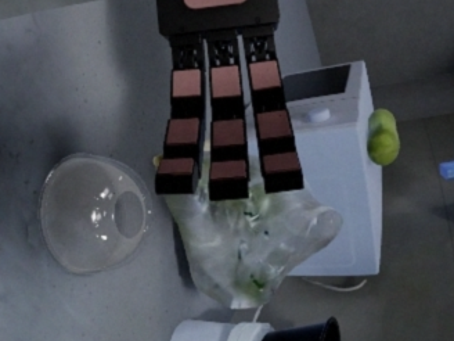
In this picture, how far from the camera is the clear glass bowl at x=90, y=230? 36.0 cm.
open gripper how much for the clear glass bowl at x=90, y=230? 11.5 cm.
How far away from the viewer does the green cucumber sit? 60.5 cm.
